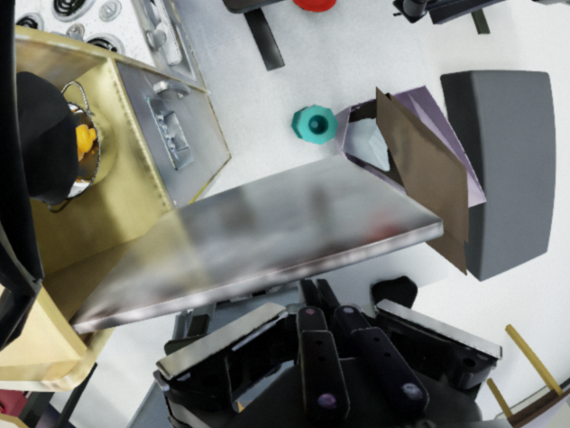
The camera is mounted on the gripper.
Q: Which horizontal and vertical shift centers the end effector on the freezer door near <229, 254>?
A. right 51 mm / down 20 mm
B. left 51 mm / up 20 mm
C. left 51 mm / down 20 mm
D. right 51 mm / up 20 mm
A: B
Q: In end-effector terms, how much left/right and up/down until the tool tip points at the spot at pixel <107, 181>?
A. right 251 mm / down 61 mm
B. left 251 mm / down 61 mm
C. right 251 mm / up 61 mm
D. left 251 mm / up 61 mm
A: D
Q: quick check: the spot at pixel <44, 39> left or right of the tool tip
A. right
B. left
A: B
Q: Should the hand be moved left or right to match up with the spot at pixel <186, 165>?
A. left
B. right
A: A
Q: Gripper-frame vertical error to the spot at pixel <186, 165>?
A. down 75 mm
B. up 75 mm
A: B
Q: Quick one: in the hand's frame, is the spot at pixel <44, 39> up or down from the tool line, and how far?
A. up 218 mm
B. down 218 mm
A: A
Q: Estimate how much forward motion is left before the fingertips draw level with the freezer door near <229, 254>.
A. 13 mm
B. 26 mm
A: A
